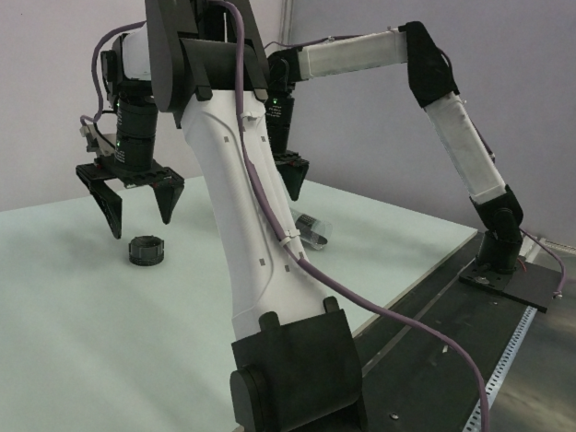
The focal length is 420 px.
what's the real distance the surface at (168, 108) to the surface at (437, 269)
Give it in cm. Answer in a sentence.
A string stretched from the surface at (168, 108) to the surface at (437, 269) would measure 64.9 cm.

Work out whether the surface at (37, 227) or the surface at (168, 108) is the more distant one. Answer in a sentence.
Of the surface at (37, 227) and the surface at (168, 108), the one farther from the camera is the surface at (37, 227).

Tell me how far into the scene the surface at (325, 250) sits, measured from the camera. Give it in cm. Answer in a sentence.
The surface at (325, 250) has a depth from the camera of 80.9 cm.

how much deeper in the frame is the surface at (437, 269) than the surface at (447, 295)
Give it in cm. Answer in a sentence.
Subtracting the depth of the surface at (447, 295) from that of the surface at (437, 269) gives 13.7 cm.

distance from camera to the surface at (146, 308), in cm? Answer in a sentence.
The depth of the surface at (146, 308) is 55.8 cm.

need distance the surface at (37, 227) to the surface at (146, 308)
Give it in cm. Answer in a sentence.
The Euclidean distance from the surface at (37, 227) to the surface at (146, 308) measures 36.1 cm.

Less than 50 cm from the camera: is that where the surface at (336, 207) is? Answer yes or no.
No

